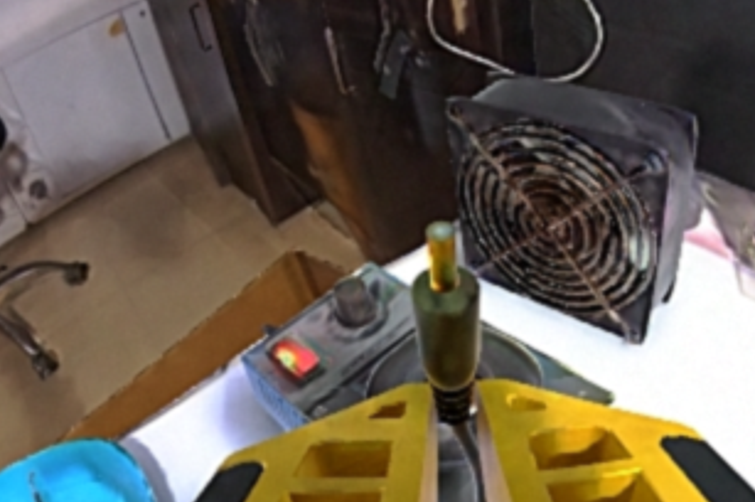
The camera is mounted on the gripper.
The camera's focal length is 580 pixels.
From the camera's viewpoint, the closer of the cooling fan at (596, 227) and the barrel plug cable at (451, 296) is the barrel plug cable.
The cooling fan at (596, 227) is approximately 12 centimeters in width.
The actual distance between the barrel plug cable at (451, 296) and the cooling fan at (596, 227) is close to 21 centimeters.
